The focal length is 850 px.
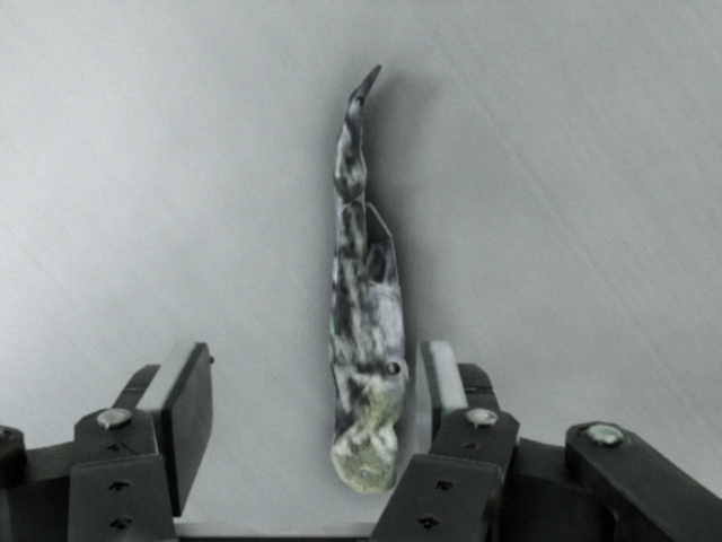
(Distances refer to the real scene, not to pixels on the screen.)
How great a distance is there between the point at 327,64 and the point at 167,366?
95 mm

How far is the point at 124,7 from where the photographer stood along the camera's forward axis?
0.217 m

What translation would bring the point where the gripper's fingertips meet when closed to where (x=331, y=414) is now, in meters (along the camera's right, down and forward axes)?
(0.001, 0.018, 0.062)

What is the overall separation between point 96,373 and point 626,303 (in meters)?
0.151

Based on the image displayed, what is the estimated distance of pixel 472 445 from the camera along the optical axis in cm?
13.0

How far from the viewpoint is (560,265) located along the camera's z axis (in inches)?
9.17

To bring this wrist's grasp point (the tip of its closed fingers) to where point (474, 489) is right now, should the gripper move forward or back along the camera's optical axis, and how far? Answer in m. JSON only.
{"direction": "back", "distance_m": 0.077}

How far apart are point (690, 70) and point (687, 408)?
0.094 meters

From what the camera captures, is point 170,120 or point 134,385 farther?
point 170,120

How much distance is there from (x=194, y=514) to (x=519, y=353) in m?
0.109

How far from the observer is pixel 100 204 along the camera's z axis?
0.232m

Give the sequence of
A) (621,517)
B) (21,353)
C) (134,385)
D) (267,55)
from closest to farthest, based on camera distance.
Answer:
(621,517) < (134,385) < (267,55) < (21,353)

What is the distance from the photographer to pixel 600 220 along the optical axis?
0.752ft

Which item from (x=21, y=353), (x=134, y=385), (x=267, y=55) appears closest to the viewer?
(x=134, y=385)

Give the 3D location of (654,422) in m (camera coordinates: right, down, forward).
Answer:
(0.084, 0.044, 0.245)

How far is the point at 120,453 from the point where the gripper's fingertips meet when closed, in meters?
0.064

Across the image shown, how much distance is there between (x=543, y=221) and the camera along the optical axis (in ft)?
0.754

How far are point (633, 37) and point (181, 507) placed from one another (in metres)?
0.156

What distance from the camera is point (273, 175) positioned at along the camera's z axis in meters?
0.228

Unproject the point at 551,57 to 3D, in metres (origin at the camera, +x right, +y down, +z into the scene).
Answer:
(0.048, -0.055, 0.218)

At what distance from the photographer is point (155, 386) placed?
0.154 meters

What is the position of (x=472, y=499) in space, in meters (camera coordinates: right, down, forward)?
(0.014, 0.028, 0.106)

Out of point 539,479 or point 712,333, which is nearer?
point 539,479

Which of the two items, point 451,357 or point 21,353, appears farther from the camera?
point 21,353

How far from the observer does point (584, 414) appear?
245mm

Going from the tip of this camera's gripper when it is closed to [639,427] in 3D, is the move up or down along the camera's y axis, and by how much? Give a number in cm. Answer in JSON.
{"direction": "down", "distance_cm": 2.2}

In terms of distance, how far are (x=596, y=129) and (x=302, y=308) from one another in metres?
0.092
